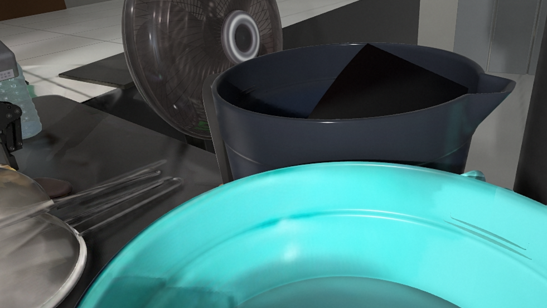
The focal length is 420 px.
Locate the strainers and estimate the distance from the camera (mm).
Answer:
(114,201), 486 mm

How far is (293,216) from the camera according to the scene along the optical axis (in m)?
0.186

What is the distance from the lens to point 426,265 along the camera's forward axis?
180mm

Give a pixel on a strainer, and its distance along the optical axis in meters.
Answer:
[2, 184], 0.397 meters

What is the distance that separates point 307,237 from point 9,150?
46.6 centimetres

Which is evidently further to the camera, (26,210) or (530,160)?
(530,160)

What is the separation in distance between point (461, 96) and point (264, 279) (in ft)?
0.404

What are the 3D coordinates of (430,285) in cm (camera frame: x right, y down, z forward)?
(6.7, 5.6, 18.2)

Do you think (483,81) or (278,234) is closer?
(278,234)

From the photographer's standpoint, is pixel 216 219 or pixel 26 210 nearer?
pixel 216 219

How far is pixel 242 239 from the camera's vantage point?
17.9 centimetres

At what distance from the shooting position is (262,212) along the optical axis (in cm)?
18.2

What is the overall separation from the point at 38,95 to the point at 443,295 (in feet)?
3.524

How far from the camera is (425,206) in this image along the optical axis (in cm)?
17.3

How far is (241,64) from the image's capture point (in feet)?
0.952

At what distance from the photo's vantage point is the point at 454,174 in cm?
16.2

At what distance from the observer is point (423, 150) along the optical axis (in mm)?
196

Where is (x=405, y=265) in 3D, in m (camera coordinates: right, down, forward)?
(0.057, 0.048, 0.185)

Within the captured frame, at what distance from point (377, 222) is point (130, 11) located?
0.505 m
